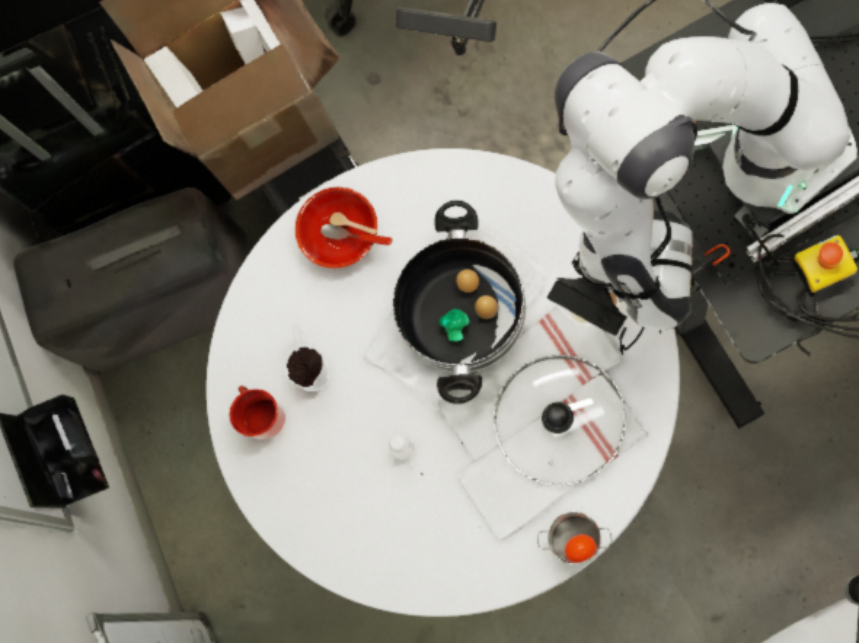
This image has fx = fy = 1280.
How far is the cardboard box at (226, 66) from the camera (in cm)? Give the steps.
True span: about 36.0 cm
Edges: (148, 111), (312, 18)
Span in pixels = sqrt((312 - 148)^2 + (111 - 18)^2) = 189 px
Depth = focal length * true span / span in pixels = 1280 * 36.0 / 189 = 243.8 cm
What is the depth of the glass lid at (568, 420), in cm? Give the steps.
True span: about 24.3 cm
Edges: (493, 420), (625, 420)
Span in pixels = 625 - 493 = 132 px
Depth = focal length * true span / span in pixels = 1280 * 24.3 / 132 = 235.6 cm
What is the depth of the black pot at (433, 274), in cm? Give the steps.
True span: about 24.5 cm
Edges: (402, 337), (513, 266)
Span in pixels = sqrt((513 - 402)^2 + (337 - 266)^2) = 132 px
Depth = focal length * true span / span in pixels = 1280 * 24.5 / 132 = 237.6 cm
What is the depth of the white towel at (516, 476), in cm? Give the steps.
True span: about 14.7 cm
Edges: (495, 448), (543, 511)
Span in pixels = sqrt((543 - 495)^2 + (511 - 448)^2) = 79 px
Depth = focal length * true span / span in pixels = 1280 * 14.7 / 79 = 238.2 cm
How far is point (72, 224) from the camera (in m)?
3.046
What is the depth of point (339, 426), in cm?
243.5
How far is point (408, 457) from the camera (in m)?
2.402
